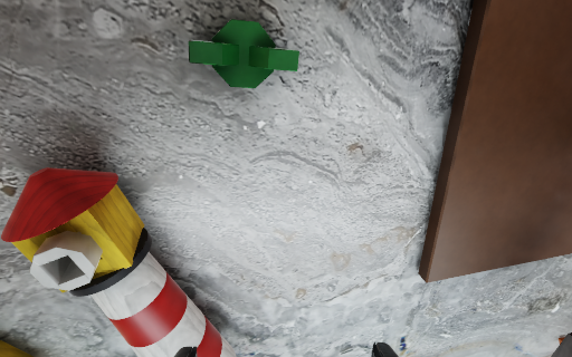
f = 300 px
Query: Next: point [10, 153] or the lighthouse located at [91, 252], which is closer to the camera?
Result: lighthouse located at [91, 252]
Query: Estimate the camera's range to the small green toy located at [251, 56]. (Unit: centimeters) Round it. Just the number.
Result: 11
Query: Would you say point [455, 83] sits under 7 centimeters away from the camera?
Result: No.
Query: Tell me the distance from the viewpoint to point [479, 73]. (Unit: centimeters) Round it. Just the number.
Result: 14
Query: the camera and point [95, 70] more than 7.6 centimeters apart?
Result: Yes.
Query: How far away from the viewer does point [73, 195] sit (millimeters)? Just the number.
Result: 105
